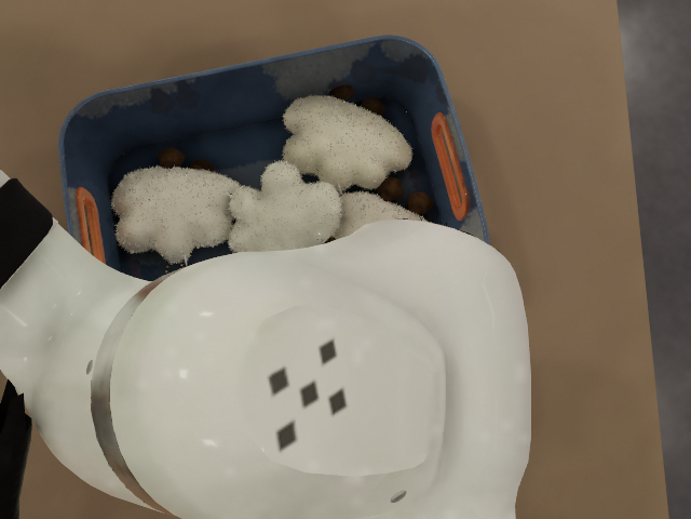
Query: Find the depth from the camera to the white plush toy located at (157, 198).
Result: Depth: 56.9 centimetres.
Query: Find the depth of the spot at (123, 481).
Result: Depth: 26.3 centimetres.
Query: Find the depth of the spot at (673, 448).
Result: Depth: 144.8 centimetres.
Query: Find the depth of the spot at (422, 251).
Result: Depth: 29.7 centimetres.
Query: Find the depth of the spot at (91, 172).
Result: Depth: 58.1 centimetres.
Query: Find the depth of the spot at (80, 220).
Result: Depth: 53.5 centimetres.
